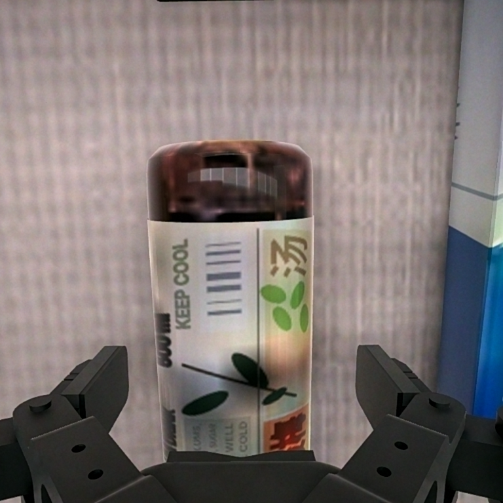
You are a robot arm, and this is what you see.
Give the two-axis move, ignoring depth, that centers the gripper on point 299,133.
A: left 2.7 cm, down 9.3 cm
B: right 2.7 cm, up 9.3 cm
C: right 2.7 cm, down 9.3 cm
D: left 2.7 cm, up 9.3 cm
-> B
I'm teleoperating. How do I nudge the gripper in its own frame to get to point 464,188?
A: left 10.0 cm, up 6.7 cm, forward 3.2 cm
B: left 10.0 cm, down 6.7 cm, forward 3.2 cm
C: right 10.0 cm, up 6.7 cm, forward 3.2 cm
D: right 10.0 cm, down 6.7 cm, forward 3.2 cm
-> C
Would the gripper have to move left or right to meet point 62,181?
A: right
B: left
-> B
